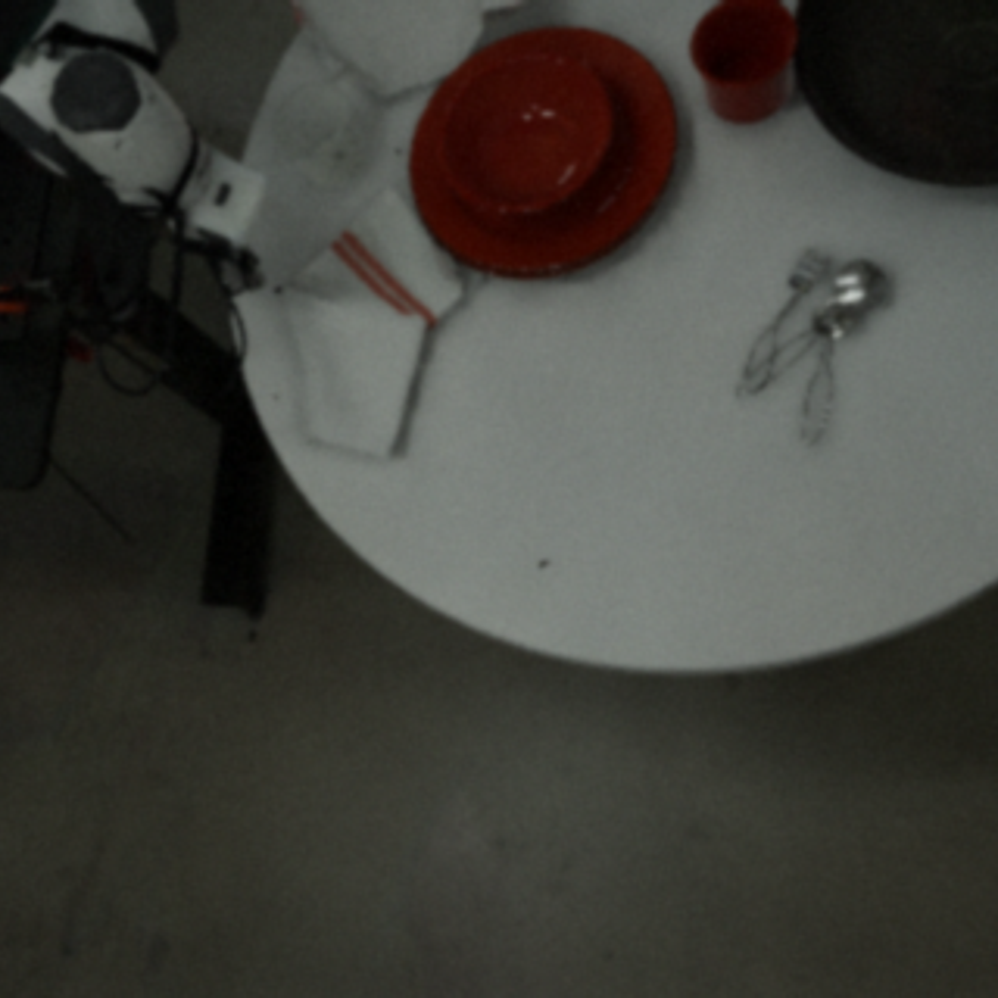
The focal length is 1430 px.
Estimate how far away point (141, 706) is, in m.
2.225
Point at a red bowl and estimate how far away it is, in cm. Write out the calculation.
Pixel: (488, 126)
Opposite edges: (439, 132), (611, 132)
Apparent size = 611 − 439 = 172 px
Physical size ≈ 16.3 cm
Depth = focal length × physical size / apparent size = 1430 × 16.3 / 172 = 135.5 cm
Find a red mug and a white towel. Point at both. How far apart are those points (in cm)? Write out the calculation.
Red mug: at (746, 51), depth ≈ 136.4 cm
White towel: at (391, 266), depth ≈ 142.1 cm
Offset across the image ≈ 38.8 cm
Depth offset = 142.1 − 136.4 = 5.7 cm
Distance = √(offset across the image² + depth offset²) = √(38.8² + 5.7²) = 39.2 cm
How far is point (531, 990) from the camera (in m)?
1.920
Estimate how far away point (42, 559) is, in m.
2.355
